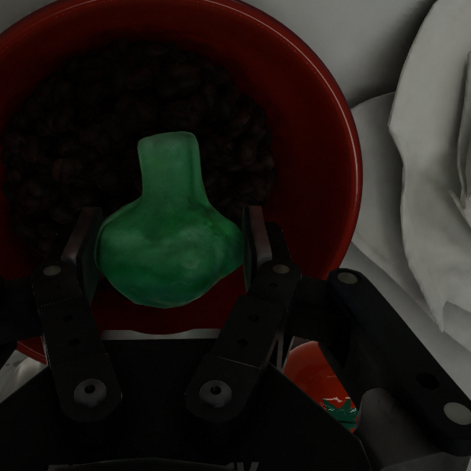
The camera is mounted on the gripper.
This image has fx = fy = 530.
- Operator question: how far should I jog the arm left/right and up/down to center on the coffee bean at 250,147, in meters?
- Right: 0.032 m and up: 0.018 m
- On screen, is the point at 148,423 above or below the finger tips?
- Below
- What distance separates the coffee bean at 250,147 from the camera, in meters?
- 0.226 m
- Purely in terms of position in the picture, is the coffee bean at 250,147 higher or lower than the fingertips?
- Higher
